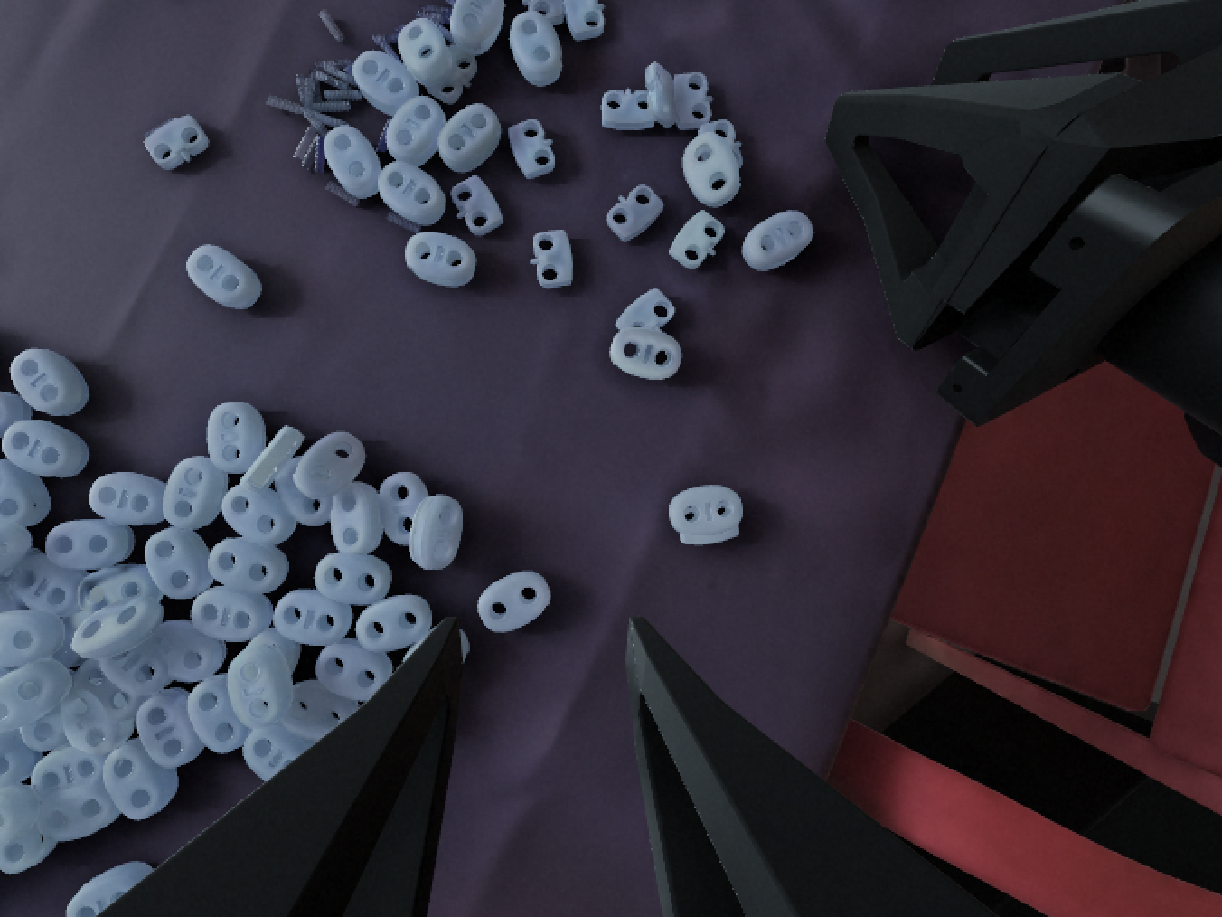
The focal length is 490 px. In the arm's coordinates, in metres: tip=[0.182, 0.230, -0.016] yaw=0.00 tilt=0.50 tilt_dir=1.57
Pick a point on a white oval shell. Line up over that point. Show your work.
White oval shell: pixel (499, 590)
Spot straight below the gripper: (544, 597)
Error right in the picture: about -0.014 m
Error up in the picture: about 0.002 m
Picture right, in the arm's axes = (cos(yaw), sin(yaw)) = (cos(0.00), sin(0.00)) = (1.000, 0.000)
Picture up, in the arm's axes = (-sin(yaw), cos(yaw)) = (0.000, 1.000)
Move = error right * picture right + error up * picture up = -0.014 * (1.000, 0.000) + 0.002 * (0.000, 1.000) = (-0.014, 0.002) m
New position = tip + move = (0.182, 0.230) + (-0.014, 0.002) = (0.168, 0.232) m
Length of the move = sqrt((-0.014)^2 + 0.002^2) = 0.014 m
Lined up before the move (within 0.02 m)? 0.014 < 0.02, so yes
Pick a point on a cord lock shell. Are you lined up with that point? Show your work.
Cord lock shell: pixel (131, 782)
Spot straight below the gripper: (544, 597)
Error right in the picture: about -0.121 m
Error up in the picture: about -0.052 m
Picture right, in the arm's axes = (cos(yaw), sin(yaw)) = (cos(0.00), sin(0.00)) = (1.000, 0.000)
Picture up, in the arm's axes = (-sin(yaw), cos(yaw)) = (0.000, 1.000)
Move = error right * picture right + error up * picture up = -0.121 * (1.000, 0.000) + (-0.052) * (0.000, 1.000) = (-0.121, -0.052) m
New position = tip + move = (0.182, 0.230) + (-0.121, -0.052) = (0.061, 0.178) m
Length of the move = sqrt((-0.121)^2 + (-0.052)^2) = 0.132 m
Lined up (within 0.02 m)? 0.132 >= 0.02, so no
